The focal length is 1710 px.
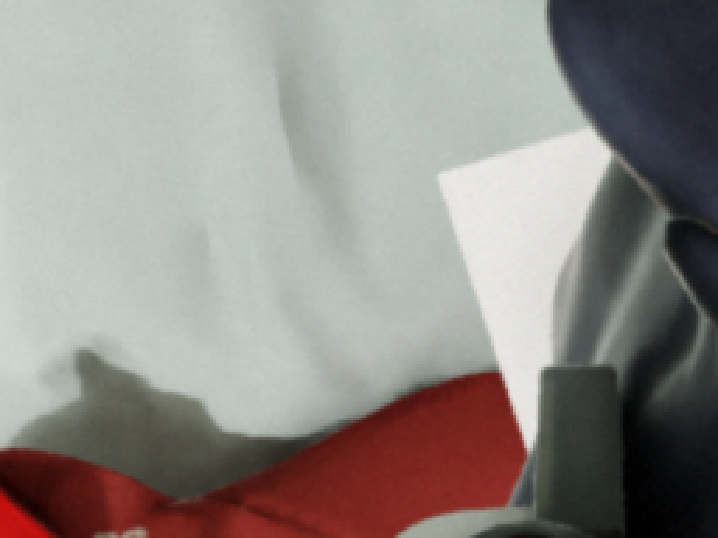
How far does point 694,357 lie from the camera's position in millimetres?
149

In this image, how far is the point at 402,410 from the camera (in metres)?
0.411

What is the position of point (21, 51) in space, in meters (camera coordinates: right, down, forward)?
(-0.074, -0.048, 0.391)

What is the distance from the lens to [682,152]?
0.428 ft

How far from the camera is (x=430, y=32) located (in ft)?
1.228

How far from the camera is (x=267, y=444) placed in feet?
1.380

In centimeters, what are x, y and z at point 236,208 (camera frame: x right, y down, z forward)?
(-2.7, -1.3, 39.0)

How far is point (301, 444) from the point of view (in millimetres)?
420

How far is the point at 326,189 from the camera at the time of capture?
39.0 cm

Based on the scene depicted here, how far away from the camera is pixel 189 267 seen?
404 millimetres

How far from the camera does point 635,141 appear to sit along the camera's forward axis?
0.132 metres
